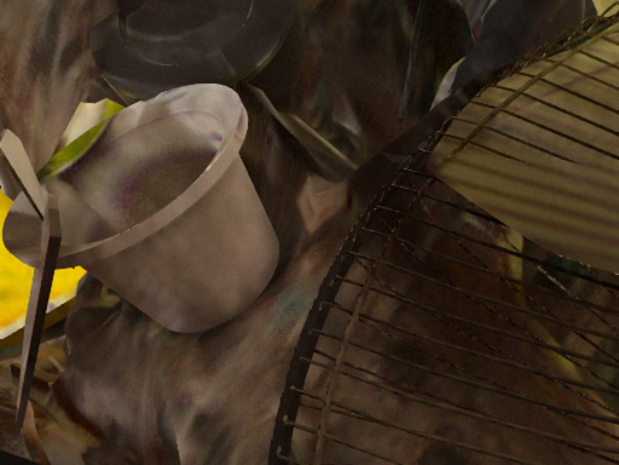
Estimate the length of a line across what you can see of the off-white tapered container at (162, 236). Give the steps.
Real size ≈ 15.9 cm
Edge pixels: (130, 105), (186, 332)
Size in the image = √((186 − 130)² + (332 − 105)²) = 234 px
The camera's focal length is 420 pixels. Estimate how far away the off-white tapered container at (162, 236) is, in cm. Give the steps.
Depth = focal length × real size / size in the image = 420 × 15.9 / 234 = 28.5 cm
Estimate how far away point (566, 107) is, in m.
0.156
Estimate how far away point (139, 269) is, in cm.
21.5
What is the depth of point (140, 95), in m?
0.288
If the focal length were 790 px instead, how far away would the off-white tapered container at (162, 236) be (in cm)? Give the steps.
Depth = focal length × real size / size in the image = 790 × 15.9 / 234 = 53.7 cm
